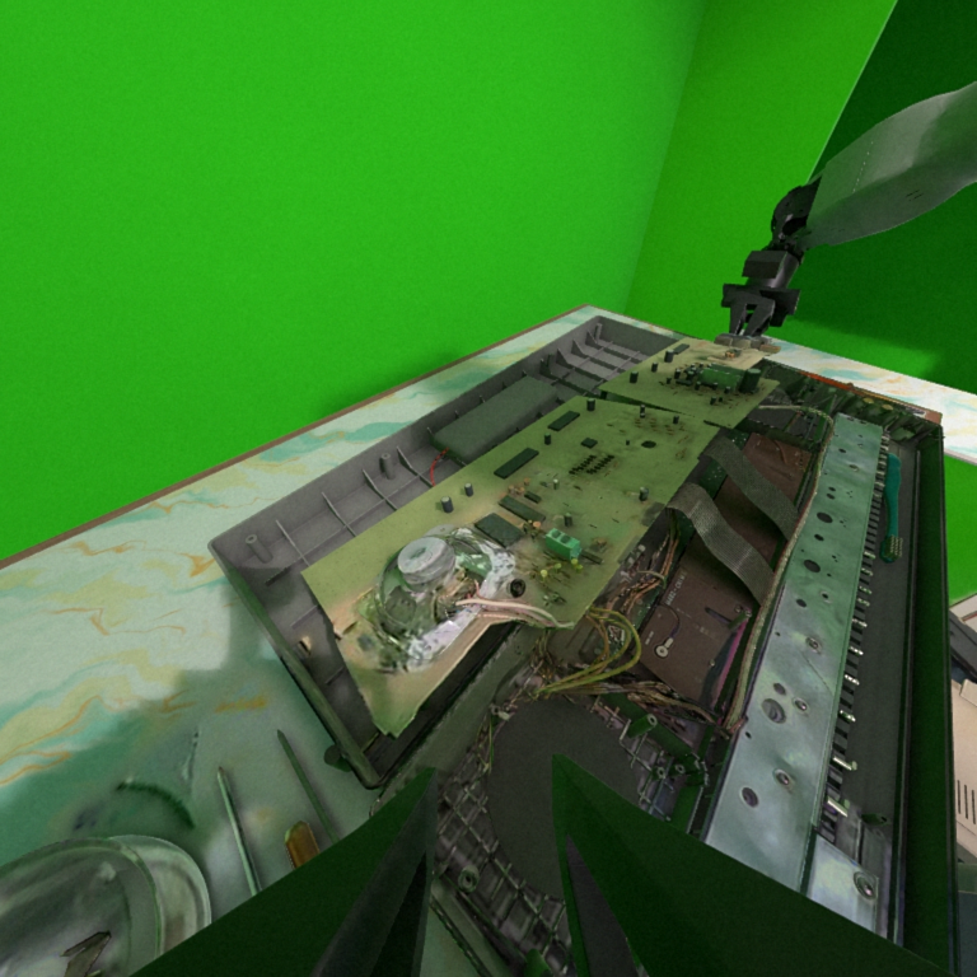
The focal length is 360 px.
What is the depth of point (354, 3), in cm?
44.8
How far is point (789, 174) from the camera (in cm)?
90.2
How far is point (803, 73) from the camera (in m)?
0.81
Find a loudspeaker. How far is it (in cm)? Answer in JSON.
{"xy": [443, 574], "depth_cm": 24.2}
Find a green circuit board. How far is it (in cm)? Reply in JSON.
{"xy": [734, 391], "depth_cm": 43.2}
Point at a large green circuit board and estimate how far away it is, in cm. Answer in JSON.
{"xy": [583, 504], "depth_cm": 31.4}
